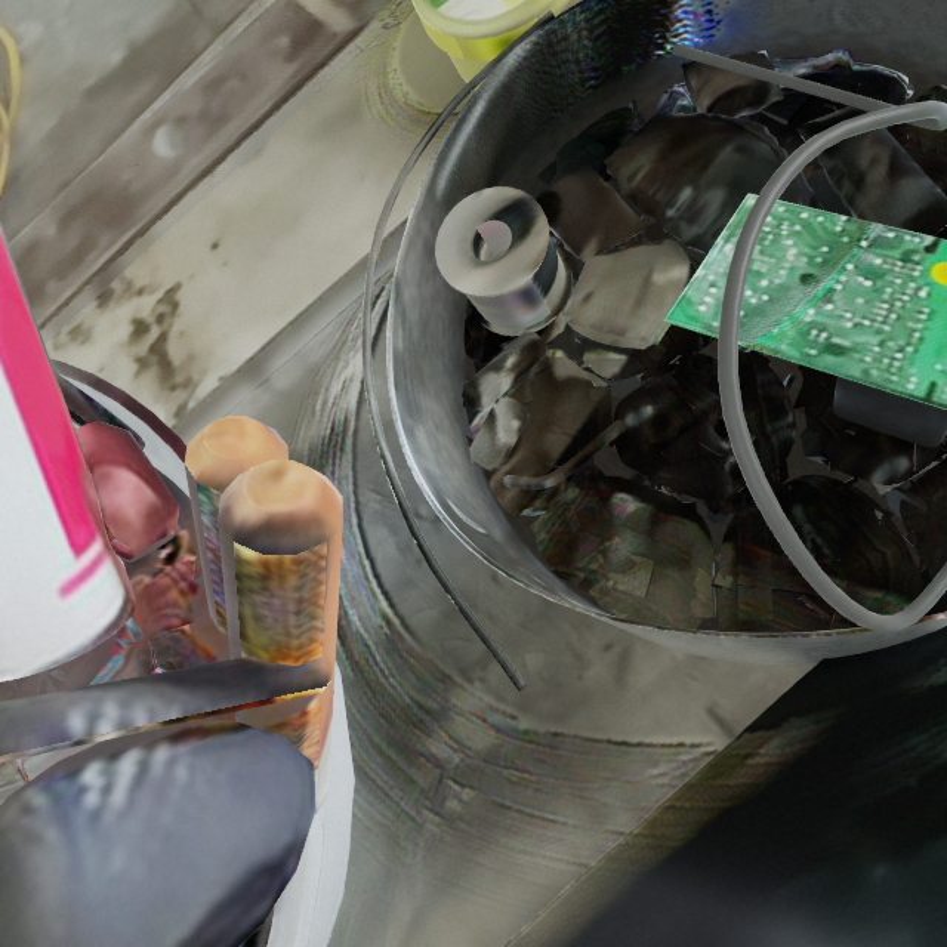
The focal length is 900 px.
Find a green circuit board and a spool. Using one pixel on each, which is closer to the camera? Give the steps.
Green circuit board: pixel (875, 329), depth: about 27.6 cm
Spool: pixel (491, 227), depth: about 37.0 cm
Comparison: 27.6 < 37.0
Closer: green circuit board
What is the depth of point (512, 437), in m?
0.376
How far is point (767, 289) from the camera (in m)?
0.291
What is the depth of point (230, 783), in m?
0.171
